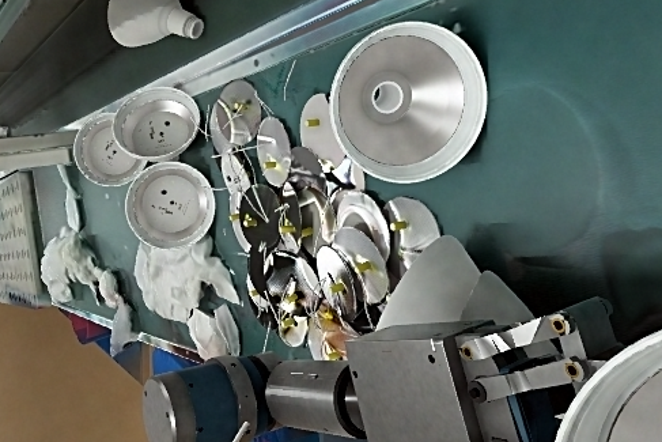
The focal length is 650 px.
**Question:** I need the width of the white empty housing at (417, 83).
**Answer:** 0.116 meters

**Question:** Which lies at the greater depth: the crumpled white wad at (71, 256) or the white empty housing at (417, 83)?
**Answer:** the crumpled white wad

